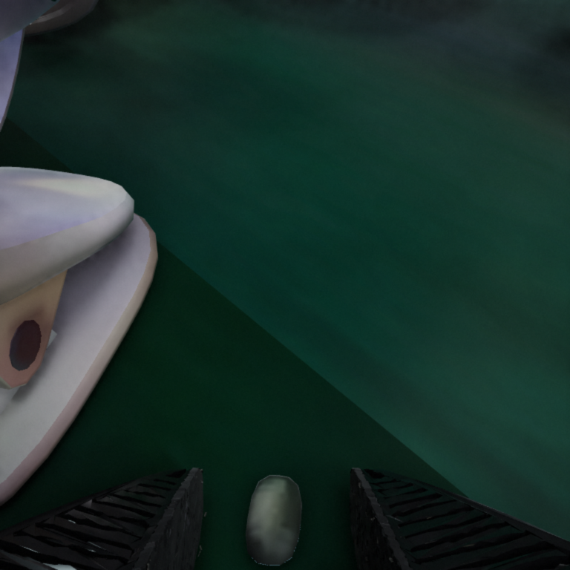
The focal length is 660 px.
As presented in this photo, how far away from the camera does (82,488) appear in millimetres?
132

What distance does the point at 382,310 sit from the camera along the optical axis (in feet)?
0.57

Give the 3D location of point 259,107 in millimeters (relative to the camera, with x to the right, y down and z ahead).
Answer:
(-10, -70, 258)

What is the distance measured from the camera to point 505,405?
0.15m

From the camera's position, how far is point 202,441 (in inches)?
5.54

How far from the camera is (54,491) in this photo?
0.13 meters

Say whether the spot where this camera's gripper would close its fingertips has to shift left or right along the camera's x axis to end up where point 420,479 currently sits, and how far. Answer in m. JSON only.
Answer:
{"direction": "right", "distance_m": 0.029}

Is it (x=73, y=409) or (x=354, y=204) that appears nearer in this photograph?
(x=73, y=409)

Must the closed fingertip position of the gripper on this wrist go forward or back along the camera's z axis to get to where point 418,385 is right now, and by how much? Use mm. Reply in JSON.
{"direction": "forward", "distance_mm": 35}

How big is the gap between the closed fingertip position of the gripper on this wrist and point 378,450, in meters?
0.03

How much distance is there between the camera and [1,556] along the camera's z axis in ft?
0.26

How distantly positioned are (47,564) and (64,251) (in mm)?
72

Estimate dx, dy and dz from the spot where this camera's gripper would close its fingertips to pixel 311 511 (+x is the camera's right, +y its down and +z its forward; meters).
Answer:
(0.007, 0.007, 0.009)

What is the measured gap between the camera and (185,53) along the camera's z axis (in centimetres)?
29.8

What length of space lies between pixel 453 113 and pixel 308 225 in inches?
3.67

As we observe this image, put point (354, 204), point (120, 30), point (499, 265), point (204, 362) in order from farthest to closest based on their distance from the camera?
1. point (120, 30)
2. point (354, 204)
3. point (499, 265)
4. point (204, 362)

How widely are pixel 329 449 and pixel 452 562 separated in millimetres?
62

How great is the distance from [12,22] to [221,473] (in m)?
0.10

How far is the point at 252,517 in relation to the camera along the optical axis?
0.12 meters

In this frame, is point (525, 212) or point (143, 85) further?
point (143, 85)

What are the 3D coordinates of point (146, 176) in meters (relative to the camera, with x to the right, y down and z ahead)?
(-0.047, -0.037, 0.221)

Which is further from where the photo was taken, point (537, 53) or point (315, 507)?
point (537, 53)

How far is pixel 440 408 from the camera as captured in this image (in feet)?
0.49

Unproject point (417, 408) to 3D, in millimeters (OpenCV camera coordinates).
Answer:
(30, 28, 149)

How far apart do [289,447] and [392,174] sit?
11.6 centimetres

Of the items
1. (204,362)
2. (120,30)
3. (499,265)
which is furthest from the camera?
(120,30)
